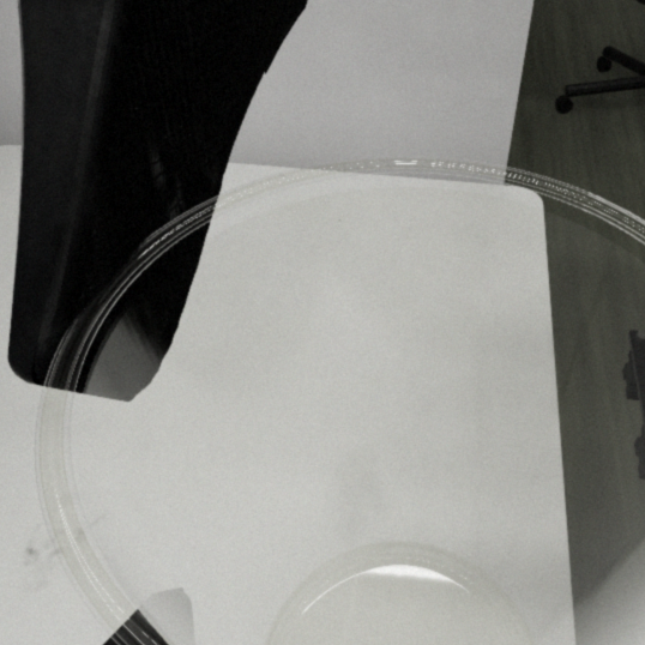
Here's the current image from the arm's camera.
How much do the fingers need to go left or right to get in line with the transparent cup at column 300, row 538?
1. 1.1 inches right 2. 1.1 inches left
2
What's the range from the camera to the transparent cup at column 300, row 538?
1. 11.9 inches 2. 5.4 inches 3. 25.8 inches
2
